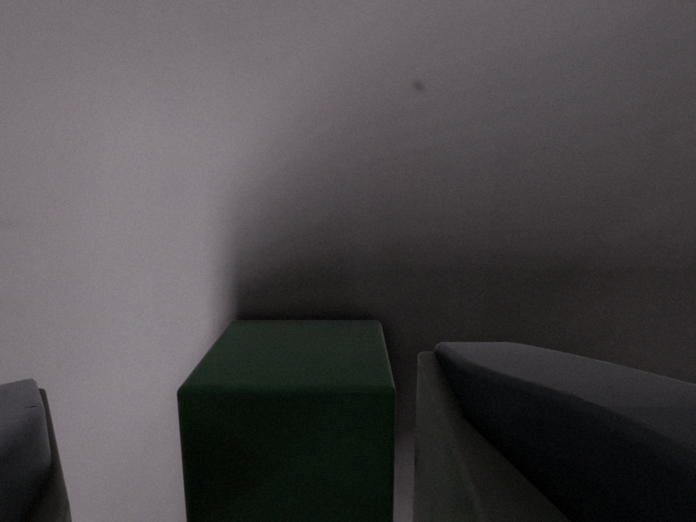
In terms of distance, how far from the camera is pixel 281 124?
11.3 cm

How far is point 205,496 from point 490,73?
11.1 cm

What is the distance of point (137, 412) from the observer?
5.04 inches

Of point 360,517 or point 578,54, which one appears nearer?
point 360,517

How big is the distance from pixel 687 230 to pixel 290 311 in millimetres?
105

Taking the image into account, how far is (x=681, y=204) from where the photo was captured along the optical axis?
0.117 m

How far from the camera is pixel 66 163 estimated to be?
11.5 centimetres

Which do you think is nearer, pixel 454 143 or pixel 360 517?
pixel 360 517

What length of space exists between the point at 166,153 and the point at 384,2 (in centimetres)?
6.4

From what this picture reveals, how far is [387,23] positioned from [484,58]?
0.025 meters

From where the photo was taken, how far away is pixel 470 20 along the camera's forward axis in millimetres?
109

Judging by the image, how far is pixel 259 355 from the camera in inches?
3.84

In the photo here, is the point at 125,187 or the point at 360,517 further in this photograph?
the point at 125,187

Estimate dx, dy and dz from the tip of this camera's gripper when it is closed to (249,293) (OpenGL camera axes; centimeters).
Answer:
(-2.5, 3.5, -3.4)

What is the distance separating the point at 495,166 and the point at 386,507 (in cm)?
8.1

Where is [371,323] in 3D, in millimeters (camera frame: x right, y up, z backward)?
(6, -16, -118)

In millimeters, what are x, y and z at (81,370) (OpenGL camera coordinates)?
(-73, -30, -125)

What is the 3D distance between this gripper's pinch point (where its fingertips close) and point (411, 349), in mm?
46

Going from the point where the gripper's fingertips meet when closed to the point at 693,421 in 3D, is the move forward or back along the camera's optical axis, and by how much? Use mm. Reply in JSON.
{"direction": "back", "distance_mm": 49}

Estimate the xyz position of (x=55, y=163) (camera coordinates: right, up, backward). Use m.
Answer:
(-0.073, 0.024, -0.115)

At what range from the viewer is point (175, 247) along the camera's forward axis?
4.68 inches

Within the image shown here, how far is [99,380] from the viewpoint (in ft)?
0.414

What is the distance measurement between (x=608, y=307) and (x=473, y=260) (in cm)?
3.9

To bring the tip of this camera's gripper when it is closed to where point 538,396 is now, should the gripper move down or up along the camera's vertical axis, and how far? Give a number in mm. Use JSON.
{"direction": "up", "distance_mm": 29}

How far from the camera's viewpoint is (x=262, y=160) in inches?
4.52
